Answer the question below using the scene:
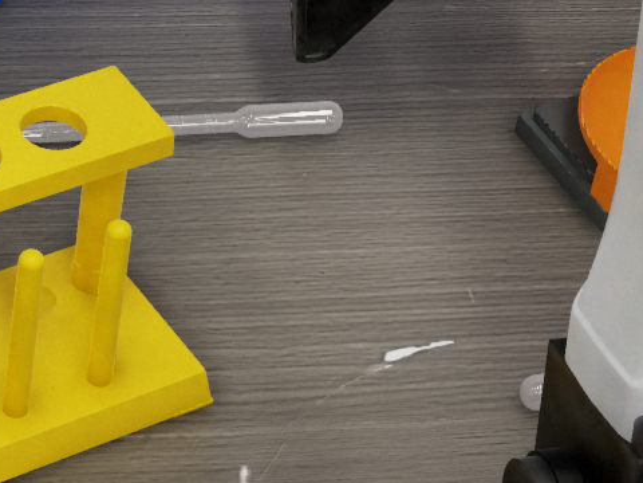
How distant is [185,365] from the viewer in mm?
1016

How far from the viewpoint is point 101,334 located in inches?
38.85

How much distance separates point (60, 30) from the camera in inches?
45.72

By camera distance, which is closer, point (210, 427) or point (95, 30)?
point (210, 427)

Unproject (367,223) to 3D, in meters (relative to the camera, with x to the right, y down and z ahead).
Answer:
(0.017, -0.007, 1.105)

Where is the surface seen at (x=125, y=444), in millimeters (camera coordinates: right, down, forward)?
(-65, 67, 1006)

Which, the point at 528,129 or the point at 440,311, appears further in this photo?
the point at 528,129

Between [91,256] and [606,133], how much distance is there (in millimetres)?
220

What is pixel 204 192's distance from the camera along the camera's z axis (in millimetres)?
1104

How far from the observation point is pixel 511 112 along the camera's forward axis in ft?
3.82

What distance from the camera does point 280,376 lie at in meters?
1.04

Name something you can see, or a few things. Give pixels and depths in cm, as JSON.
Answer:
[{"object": "yellow test tube rack", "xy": [64, 338], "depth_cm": 101.7}, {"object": "long clear plastic pipette", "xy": [265, 124], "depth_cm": 112.3}]

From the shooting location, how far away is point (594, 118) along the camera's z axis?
1.14 m

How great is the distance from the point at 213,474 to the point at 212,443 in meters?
0.01

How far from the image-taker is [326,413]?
1.03m

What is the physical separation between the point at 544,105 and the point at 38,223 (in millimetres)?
201

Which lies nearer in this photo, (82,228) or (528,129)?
(82,228)
